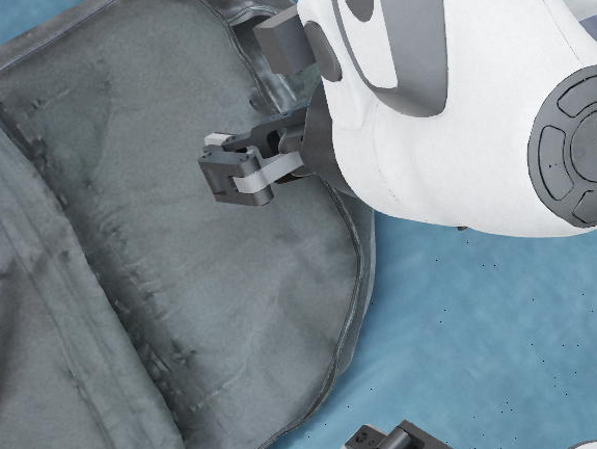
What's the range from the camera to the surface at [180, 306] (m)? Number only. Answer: 1.29
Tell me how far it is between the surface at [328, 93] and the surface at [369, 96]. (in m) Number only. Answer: 0.03
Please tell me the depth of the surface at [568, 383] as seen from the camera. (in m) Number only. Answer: 1.33
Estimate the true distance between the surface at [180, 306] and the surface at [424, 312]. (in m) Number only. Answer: 0.15
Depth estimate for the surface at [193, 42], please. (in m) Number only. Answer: 1.28
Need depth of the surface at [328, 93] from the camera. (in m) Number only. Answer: 1.07
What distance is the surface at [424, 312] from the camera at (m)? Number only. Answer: 1.33
